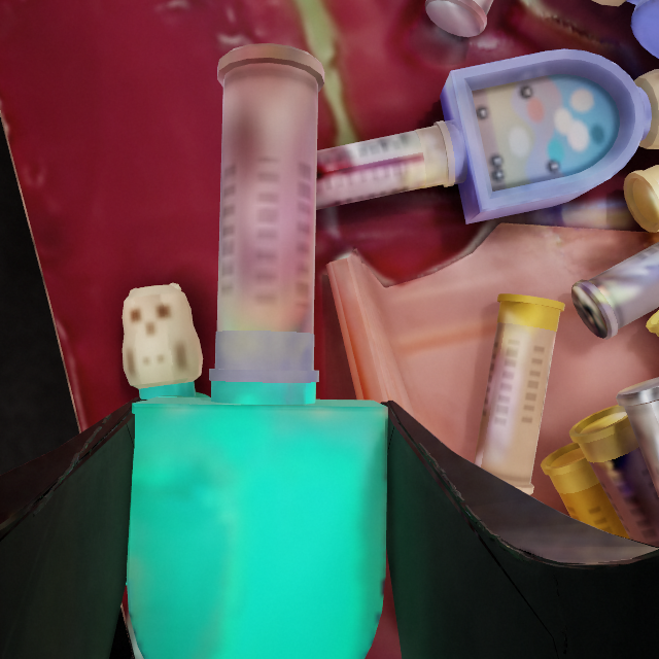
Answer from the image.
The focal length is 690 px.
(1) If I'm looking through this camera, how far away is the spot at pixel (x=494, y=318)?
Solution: 257 mm
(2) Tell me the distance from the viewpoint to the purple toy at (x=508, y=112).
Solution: 238 mm
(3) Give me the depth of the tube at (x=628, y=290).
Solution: 235 mm
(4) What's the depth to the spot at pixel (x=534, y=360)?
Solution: 235 mm
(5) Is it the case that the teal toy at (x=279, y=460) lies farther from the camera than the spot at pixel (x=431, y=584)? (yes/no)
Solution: yes
